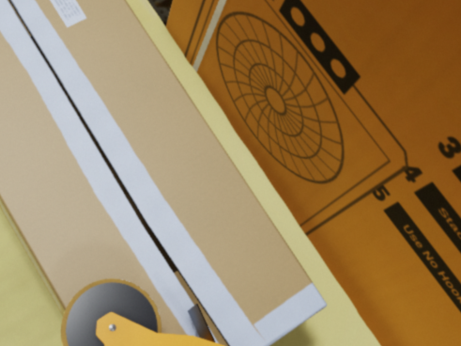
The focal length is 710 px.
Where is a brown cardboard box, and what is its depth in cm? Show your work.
Position in the image: (153, 185)
Opposite edges: (6, 219), (190, 97)
Apparent size = √((190 − 6)² + (219 − 97)²) = 221 px
True size ≈ 26.4 cm
Distance from the camera = focal length × true size ÷ apparent size = 710 × 26.4 ÷ 221 = 84.8 cm
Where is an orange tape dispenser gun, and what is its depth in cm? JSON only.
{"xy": [103, 343], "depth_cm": 70.3}
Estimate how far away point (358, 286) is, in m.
0.99
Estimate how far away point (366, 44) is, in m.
0.68
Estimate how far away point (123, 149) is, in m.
0.85
